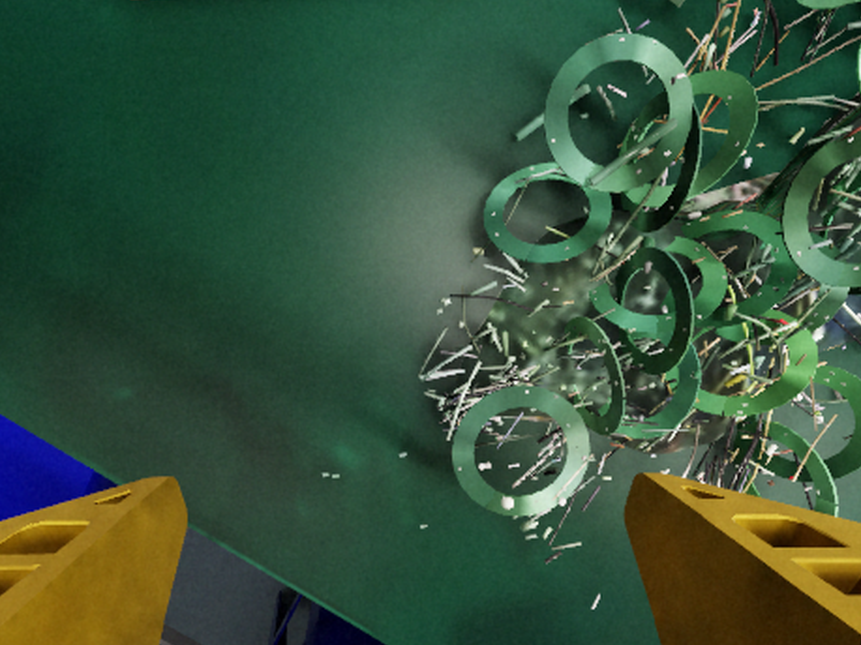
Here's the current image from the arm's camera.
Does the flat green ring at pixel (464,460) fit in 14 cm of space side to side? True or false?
True.
